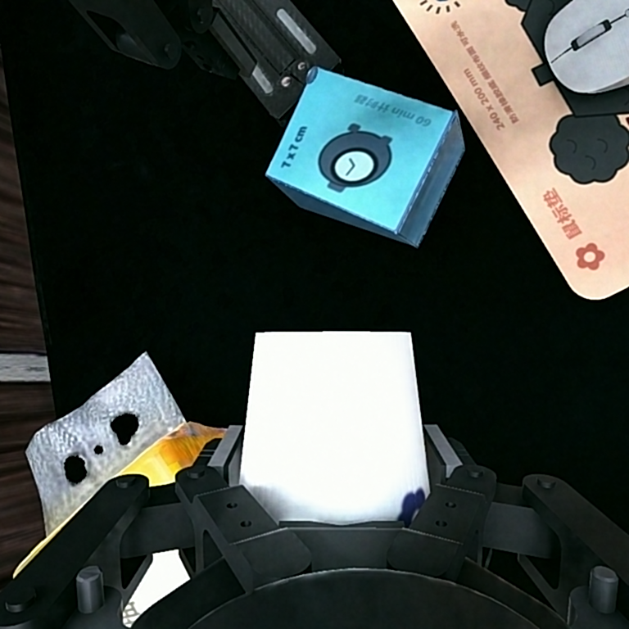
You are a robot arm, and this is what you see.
Prompt: Tell me how wide the small blue box is. Round it.
Response: The small blue box: about 11 centimetres.

Prompt: please estimate depth for the small blue box
Round it.
Response: Approximately 30 centimetres.

